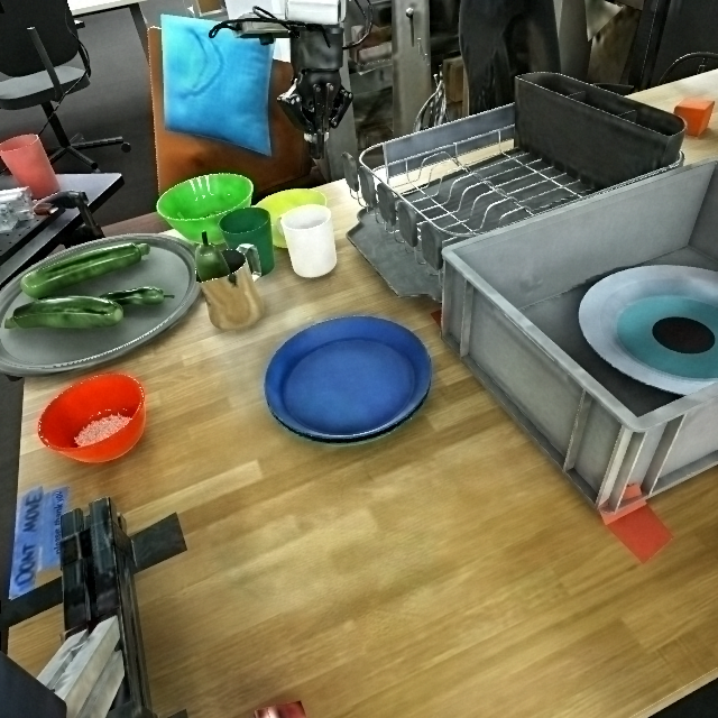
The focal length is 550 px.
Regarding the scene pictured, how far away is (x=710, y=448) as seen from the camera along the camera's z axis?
0.507 meters

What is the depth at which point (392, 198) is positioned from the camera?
2.329 ft

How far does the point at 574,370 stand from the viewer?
0.455 m

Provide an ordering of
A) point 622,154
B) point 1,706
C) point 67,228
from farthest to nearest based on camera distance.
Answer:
point 67,228
point 622,154
point 1,706

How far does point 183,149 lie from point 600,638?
100.22 inches

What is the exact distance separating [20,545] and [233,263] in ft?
1.334

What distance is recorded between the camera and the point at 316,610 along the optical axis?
0.457m

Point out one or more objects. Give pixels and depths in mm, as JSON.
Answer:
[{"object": "white cup", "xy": [313, 251], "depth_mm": 777}, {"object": "grey dish rack", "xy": [490, 130], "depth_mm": 917}, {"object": "utensil holder", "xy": [559, 106], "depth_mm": 807}, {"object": "green zucchini", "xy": [109, 310], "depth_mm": 747}, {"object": "red-orange bowl", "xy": [77, 413], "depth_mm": 623}, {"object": "blue plate", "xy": [387, 381], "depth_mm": 624}]

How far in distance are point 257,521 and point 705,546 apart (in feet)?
1.278

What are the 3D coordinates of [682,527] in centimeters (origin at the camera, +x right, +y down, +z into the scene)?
(27.7, 14.5, 47.4)

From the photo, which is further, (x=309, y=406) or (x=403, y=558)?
(x=309, y=406)

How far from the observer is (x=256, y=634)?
449mm

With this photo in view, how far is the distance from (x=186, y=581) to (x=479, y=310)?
1.272 feet

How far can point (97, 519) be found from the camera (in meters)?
0.493

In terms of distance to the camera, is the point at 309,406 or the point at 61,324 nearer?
the point at 309,406

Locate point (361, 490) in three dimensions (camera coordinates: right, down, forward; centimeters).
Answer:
(0.3, 12.8, 53.7)

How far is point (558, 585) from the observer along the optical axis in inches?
17.73

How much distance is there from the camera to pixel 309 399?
61.9 cm
